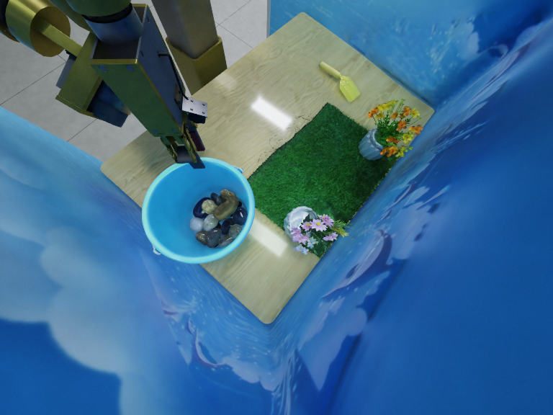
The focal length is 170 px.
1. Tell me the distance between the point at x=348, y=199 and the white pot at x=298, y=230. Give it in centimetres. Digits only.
25.4
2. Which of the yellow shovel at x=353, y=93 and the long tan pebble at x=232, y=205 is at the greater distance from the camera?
yellow shovel
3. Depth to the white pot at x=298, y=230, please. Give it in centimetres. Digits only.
39.7
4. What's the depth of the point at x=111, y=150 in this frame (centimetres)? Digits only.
130.1
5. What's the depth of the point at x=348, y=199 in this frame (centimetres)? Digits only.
55.6
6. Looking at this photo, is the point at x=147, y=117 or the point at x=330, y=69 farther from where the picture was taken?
point at x=330, y=69
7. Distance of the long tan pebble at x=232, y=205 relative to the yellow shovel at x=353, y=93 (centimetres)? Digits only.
61.0
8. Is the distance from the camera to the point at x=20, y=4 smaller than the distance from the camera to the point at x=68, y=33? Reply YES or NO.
YES.
